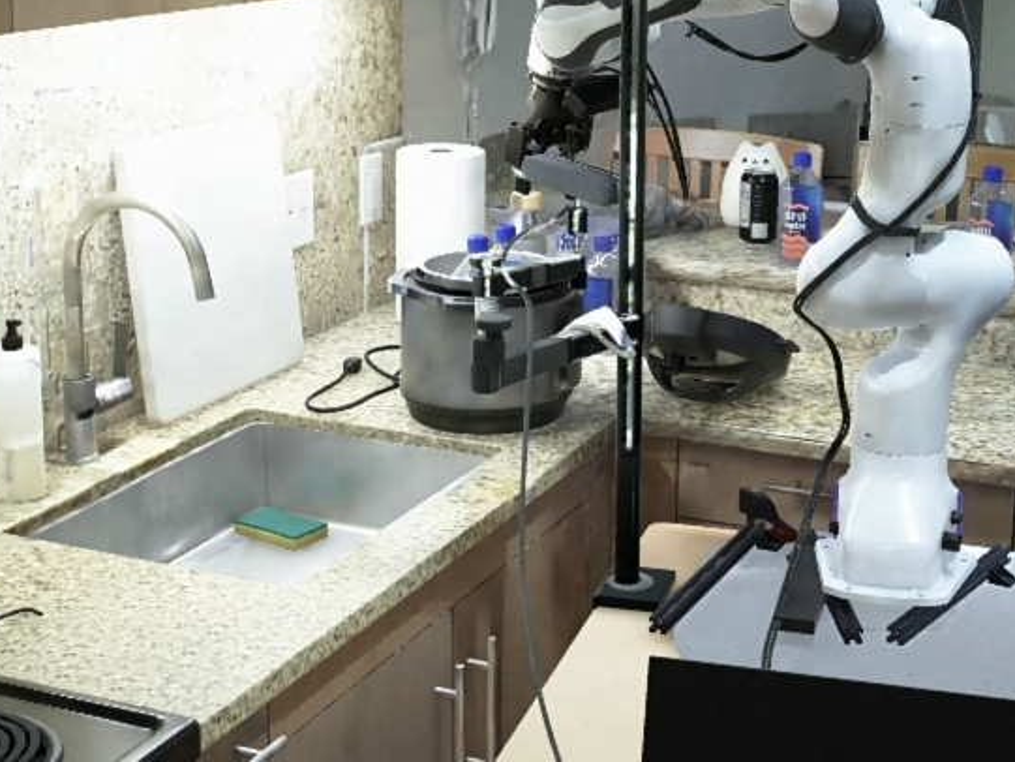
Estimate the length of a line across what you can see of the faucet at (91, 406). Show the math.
Real span ≈ 11.0 cm
Edge pixels: (90, 373), (93, 459)
Span in pixels = √((93 − 90)² + (459 − 373)²) = 86 px
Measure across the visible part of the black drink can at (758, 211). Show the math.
Real span ≈ 12.9 cm
Edge pixels: (758, 167), (758, 243)
Span in pixels = 243 − 167 = 76 px
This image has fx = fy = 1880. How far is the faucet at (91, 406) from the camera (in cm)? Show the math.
Distance = focal length × real span / span in pixels = 1880 × 11.0 / 86 = 240.5 cm
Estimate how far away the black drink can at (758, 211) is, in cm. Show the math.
Distance = focal length × real span / span in pixels = 1880 × 12.9 / 76 = 319.1 cm
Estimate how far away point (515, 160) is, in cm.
249.8
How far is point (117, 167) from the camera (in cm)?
246.9
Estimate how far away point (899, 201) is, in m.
2.08
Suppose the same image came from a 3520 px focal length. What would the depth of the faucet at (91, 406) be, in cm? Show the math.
Distance = focal length × real span / span in pixels = 3520 × 11.0 / 86 = 450.2 cm
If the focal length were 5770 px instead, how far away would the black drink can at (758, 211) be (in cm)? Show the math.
Distance = focal length × real span / span in pixels = 5770 × 12.9 / 76 = 979.4 cm
